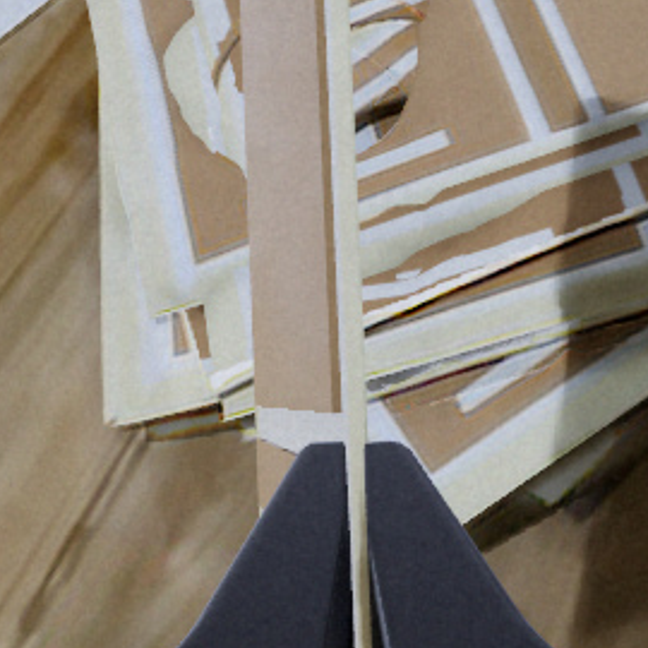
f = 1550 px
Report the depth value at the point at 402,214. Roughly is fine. The point at 402,214 sits about 17in away.
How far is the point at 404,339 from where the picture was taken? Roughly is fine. Around 17in.
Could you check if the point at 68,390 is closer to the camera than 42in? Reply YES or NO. YES.
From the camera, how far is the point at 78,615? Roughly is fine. Depth: 16in.
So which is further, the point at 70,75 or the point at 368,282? The farther one is the point at 70,75.
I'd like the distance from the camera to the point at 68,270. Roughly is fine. 19in.
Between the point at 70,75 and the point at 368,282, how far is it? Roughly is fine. Roughly 6in in a straight line.
